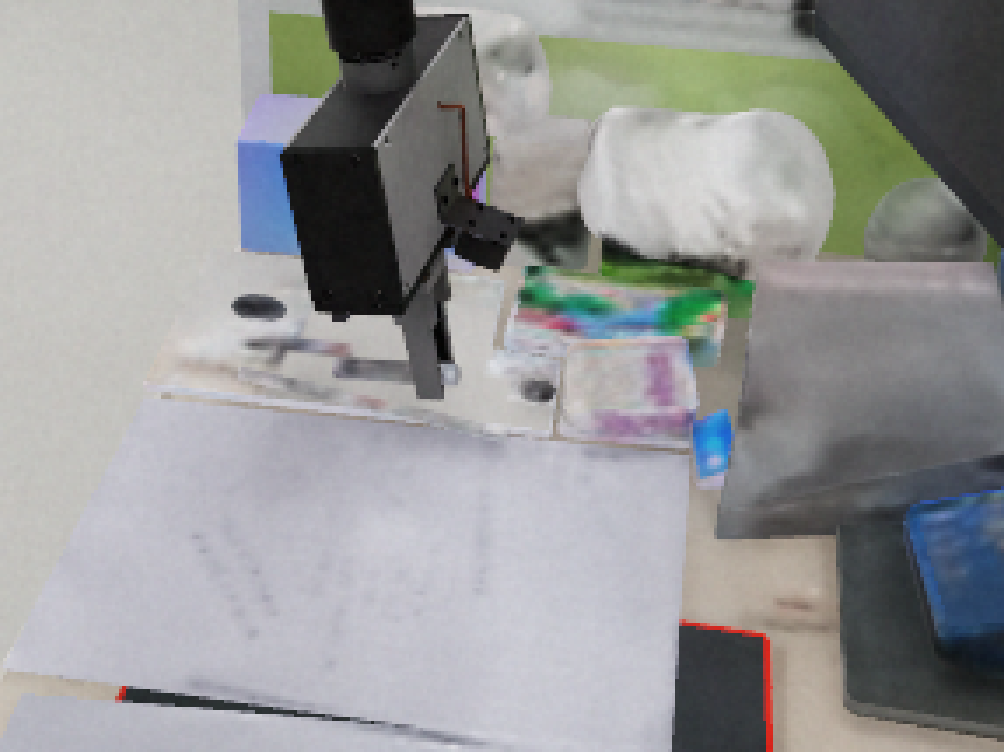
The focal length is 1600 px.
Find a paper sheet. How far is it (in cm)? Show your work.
Position in the image: (299, 599)
Opposite edges: (77, 523), (678, 610)
Size in pixels = sqrt((678 - 77)**2 + (610 - 523)**2) = 607 px
Real size ~ 29.4 cm
Distance from the camera = focal length * real size / size in pixels = 1600 * 29.4 / 607 = 77.5 cm
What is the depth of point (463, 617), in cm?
74.4
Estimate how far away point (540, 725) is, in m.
0.688
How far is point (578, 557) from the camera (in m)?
0.777
